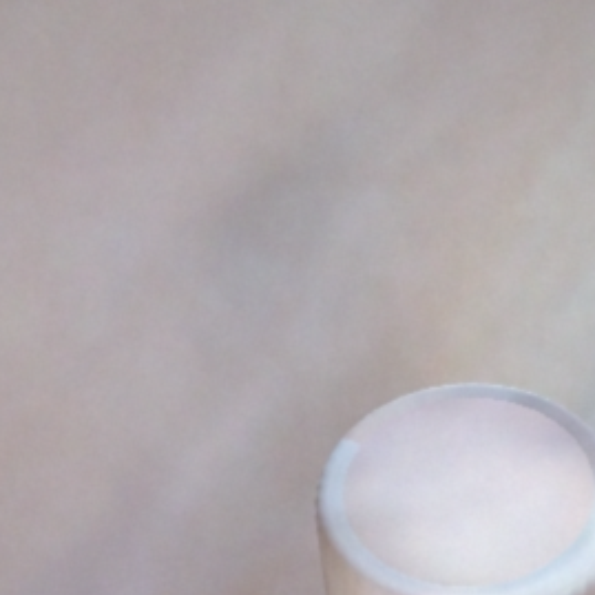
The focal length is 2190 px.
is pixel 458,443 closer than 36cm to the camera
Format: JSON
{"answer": true}

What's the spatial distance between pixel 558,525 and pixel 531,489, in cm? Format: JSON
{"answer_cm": 0.6}

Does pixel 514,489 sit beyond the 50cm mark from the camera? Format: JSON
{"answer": false}

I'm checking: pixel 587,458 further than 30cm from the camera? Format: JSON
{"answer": false}

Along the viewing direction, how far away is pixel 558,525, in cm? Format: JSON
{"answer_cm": 22.8}

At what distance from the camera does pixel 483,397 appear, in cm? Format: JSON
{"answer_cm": 24.2}

